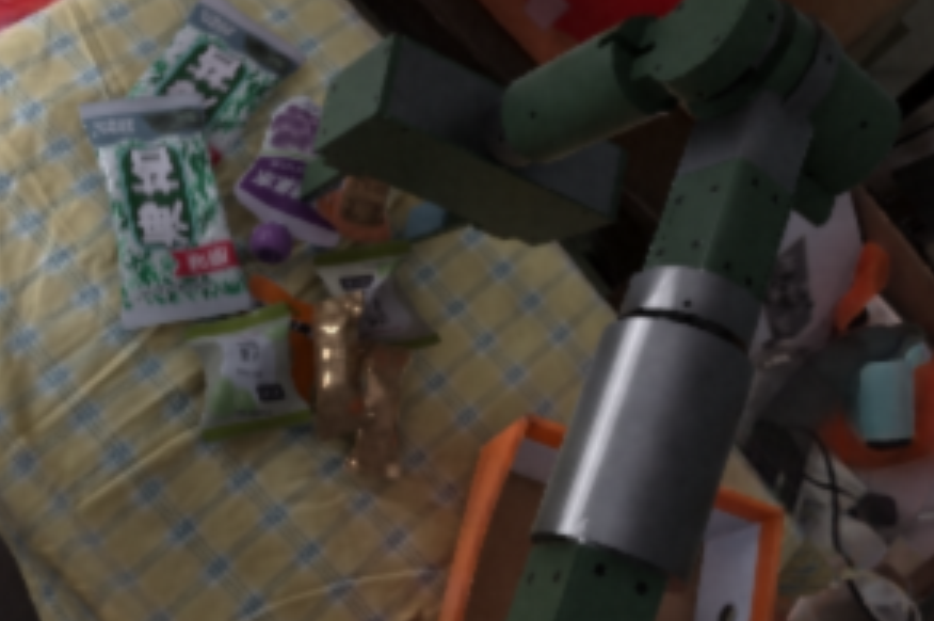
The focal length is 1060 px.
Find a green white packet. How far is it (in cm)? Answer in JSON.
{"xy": [247, 347], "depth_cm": 62.7}
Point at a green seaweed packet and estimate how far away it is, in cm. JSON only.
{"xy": [187, 244], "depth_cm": 65.3}
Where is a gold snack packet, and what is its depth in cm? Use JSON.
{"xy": [334, 315], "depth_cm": 65.8}
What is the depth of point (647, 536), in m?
0.367
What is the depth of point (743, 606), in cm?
64.4
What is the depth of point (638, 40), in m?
0.454
